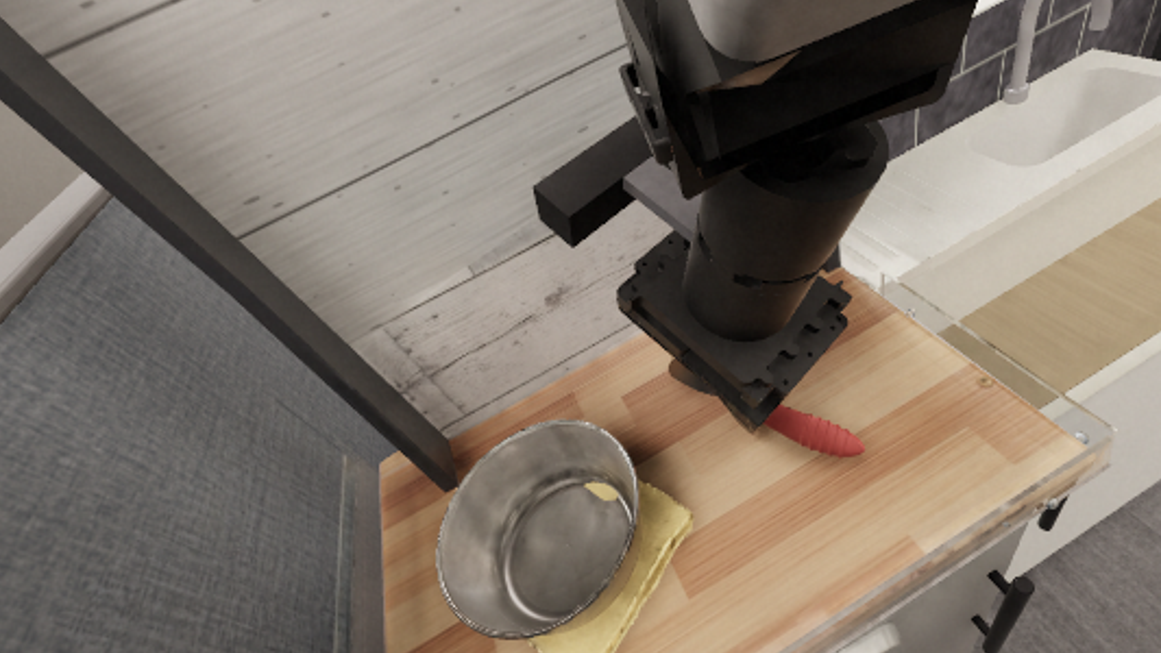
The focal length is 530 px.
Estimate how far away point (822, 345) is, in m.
0.260
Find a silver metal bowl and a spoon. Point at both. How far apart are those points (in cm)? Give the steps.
Silver metal bowl: pixel (519, 577), depth ≈ 31.4 cm
Spoon: pixel (830, 436), depth ≈ 30.7 cm
Difference across the image ≈ 20.2 cm
Depth difference = 31.4 - 30.7 = 0.7 cm
Straight-line distance = sqrt(difference across the image^2 + depth difference^2) = sqrt(20.2^2 + 0.7^2) = 20.2 cm
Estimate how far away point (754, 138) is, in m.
0.135
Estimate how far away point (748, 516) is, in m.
0.308
